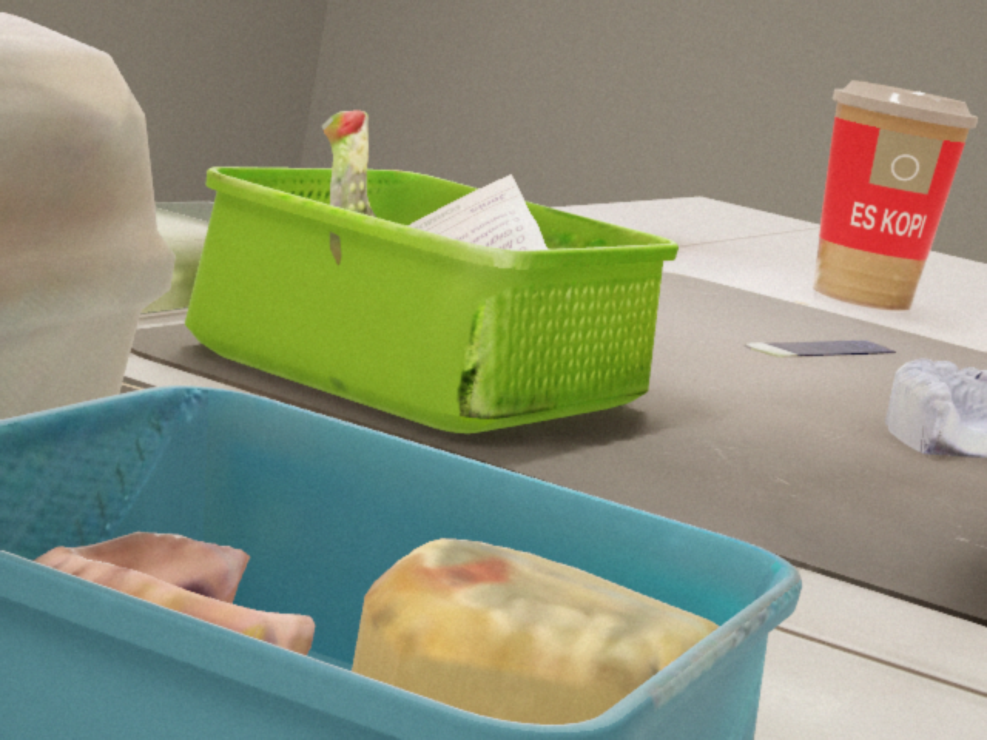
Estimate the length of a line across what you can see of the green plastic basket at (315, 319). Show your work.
True span ≈ 17.1 cm
Edges: (204, 242), (652, 359)
Span in pixels = sqrt((652 - 204)^2 + (359 - 242)^2) = 463 px
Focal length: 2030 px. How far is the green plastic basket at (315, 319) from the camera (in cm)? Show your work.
Depth = focal length * true span / span in pixels = 2030 * 17.1 / 463 = 75.0 cm
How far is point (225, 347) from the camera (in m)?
0.722
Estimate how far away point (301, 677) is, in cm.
28.2
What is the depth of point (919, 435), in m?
0.805
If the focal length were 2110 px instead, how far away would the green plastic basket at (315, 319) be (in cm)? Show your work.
Depth = focal length * true span / span in pixels = 2110 * 17.1 / 463 = 77.9 cm
